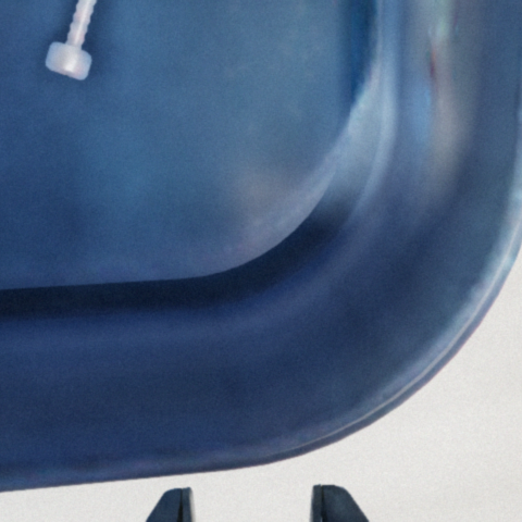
**Question:** Given the gripper's current pointing direction, how far ahead of the fingertips is the silver screw in centimeters?
**Answer:** 8.1

**Question:** Gripper aimed at the silver screw, within 3 cm? Answer yes or no.
**Answer:** No.

**Question:** How far must the fingertips go to be at point <47, 473> in centimeters?
**Answer:** 3.5

**Question:** What left/right and up/down correction puts point <397, 83> dead ahead of the jaws in centimeters? Positive means right and up.
**Answer:** (3.1, 3.4)

**Question:** What forward distance along the gripper's axis separates the fingertips from point <397, 83> in centimeters?
**Answer:** 8.2

**Question:** Is the gripper going to be short of point <161, 270> even after moving 3.6 cm in the direction it points? Answer yes or no.
**Answer:** Yes.

**Question:** Point <161, 270>, left or right of the fingertips, and how much in centimeters? Use signs: + is right.
**Answer:** -1.8

